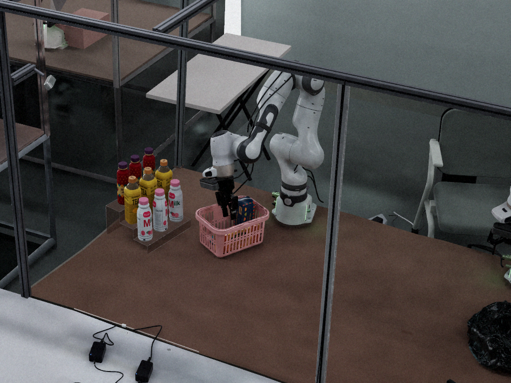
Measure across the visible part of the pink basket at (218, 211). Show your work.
True size ≈ 28.1 cm
Opposite edges: (199, 234), (264, 221)
Size in pixels = √((264 - 199)² + (234 - 221)²) = 66 px
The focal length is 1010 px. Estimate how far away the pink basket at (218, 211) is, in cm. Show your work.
Distance = focal length · true size / size in pixels = 1010 · 28.1 / 66 = 430.0 cm
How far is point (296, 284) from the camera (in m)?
4.068
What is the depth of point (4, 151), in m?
4.922
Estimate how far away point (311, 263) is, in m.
4.202
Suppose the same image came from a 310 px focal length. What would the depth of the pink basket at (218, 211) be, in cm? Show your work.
Distance = focal length · true size / size in pixels = 310 · 28.1 / 66 = 132.0 cm
